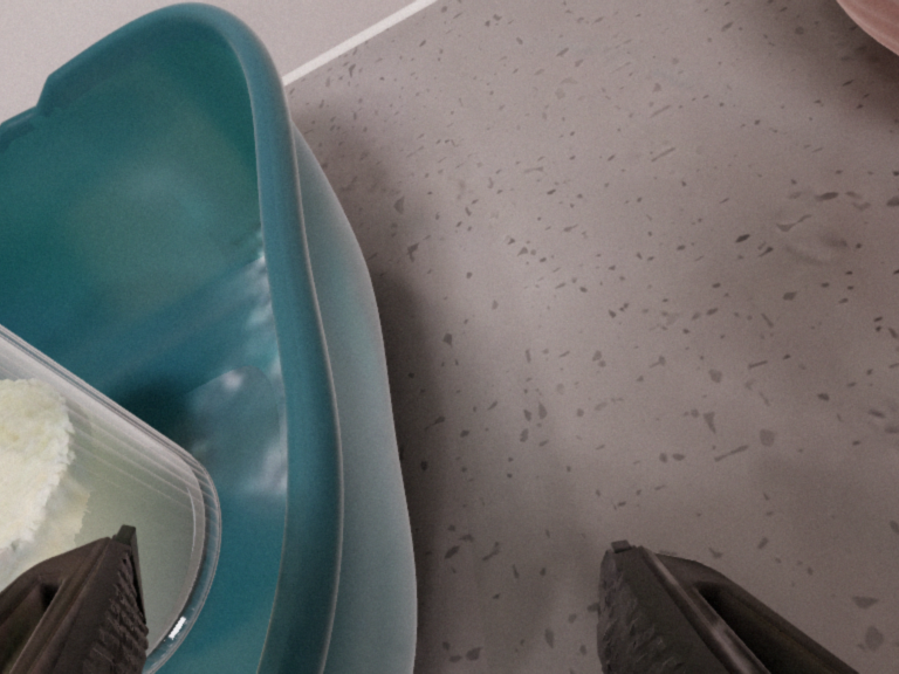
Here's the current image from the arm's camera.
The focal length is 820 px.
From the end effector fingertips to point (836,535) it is 10.4 cm.
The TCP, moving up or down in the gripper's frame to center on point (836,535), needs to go 2.7 cm down.
